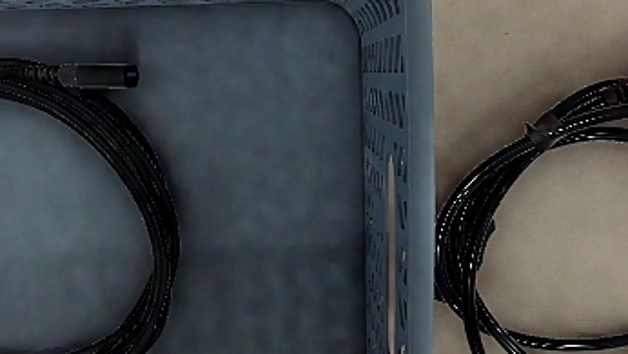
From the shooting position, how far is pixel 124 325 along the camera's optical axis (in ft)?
1.052

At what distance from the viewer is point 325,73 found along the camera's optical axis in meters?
0.314

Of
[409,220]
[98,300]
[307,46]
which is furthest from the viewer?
[98,300]

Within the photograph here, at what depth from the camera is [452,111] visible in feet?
1.058

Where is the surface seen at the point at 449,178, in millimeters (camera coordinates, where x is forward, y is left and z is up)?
(328, -67, -2)

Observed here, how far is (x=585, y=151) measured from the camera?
32.5 cm

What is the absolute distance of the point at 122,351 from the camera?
31.7 centimetres

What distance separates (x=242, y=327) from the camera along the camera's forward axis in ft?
1.105

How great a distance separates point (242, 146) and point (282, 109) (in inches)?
1.01

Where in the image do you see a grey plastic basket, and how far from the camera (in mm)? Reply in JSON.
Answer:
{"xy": [267, 115], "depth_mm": 317}

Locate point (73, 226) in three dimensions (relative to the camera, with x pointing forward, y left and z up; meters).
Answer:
(0.328, 0.118, -0.025)

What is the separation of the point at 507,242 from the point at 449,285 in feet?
0.154

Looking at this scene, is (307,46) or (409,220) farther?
(307,46)

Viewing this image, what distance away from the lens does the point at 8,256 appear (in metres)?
0.331

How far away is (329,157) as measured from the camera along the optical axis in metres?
0.321

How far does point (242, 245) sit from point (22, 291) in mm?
114

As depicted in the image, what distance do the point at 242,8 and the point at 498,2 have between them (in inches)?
4.60
